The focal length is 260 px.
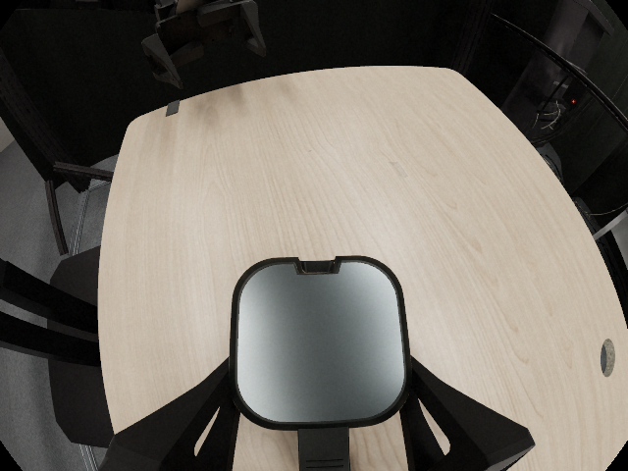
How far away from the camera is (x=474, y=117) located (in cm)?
30.9

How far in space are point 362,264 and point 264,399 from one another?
68mm

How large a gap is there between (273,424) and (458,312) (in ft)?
0.555

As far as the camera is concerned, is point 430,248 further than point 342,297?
Yes

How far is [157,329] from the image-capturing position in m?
0.173

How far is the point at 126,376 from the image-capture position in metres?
0.151

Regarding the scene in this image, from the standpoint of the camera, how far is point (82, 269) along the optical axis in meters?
0.580

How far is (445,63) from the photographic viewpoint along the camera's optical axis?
1151mm

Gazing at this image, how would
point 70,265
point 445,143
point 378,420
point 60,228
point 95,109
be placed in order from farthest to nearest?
point 95,109
point 60,228
point 70,265
point 445,143
point 378,420

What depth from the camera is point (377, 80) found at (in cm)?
33.8

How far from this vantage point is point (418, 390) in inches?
3.28

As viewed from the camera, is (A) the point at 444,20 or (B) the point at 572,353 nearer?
(B) the point at 572,353

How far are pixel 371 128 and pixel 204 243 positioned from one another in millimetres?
221

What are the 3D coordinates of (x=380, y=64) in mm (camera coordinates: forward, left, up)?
(1176, -365, 944)

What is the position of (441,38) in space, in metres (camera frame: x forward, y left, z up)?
(1.028, -0.713, 1.104)

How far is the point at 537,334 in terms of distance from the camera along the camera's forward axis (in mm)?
166

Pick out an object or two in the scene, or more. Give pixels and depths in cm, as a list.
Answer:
- jar [286, 353]: 9.0 cm

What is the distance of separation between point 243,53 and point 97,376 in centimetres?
140.0
